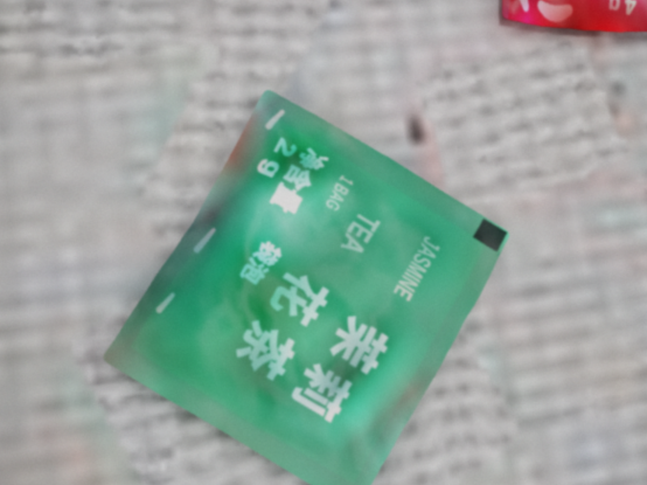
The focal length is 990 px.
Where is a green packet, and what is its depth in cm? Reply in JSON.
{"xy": [298, 299], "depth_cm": 30.1}
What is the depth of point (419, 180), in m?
0.32
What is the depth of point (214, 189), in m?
0.31
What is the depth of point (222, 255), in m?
0.30
